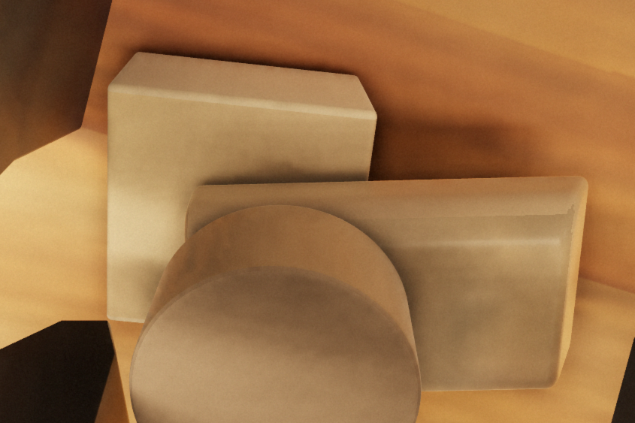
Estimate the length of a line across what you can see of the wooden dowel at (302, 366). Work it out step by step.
Actual size ≈ 2.6 cm
Endpoints: (149, 309), (419, 410)
Size in pixels = √((419 - 149)² + (410 - 309)²) = 288 px
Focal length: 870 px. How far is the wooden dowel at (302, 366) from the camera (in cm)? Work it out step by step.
Distance from the camera = focal length × actual size / size in pixels = 870 × 2.6 / 288 = 7.9 cm
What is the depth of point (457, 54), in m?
0.108
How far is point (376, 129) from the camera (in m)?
0.112
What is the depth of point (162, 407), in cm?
8.0
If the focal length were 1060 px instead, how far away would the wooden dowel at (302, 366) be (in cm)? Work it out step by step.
Distance from the camera = focal length × actual size / size in pixels = 1060 × 2.6 / 288 = 9.6 cm
